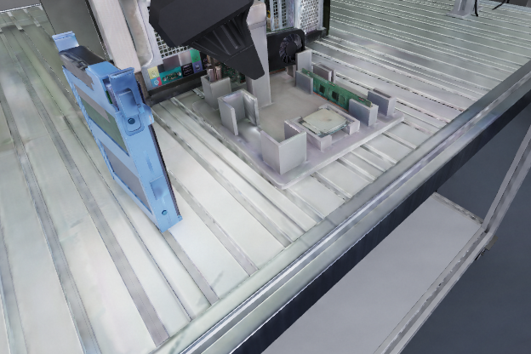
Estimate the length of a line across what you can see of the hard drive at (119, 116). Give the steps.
Actual span ≈ 17.3 cm
Edges: (87, 46), (171, 227)
Span in pixels = √((171 - 87)² + (227 - 46)²) = 200 px
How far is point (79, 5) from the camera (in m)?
0.452
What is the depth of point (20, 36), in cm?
78.6
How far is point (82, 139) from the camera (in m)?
0.442
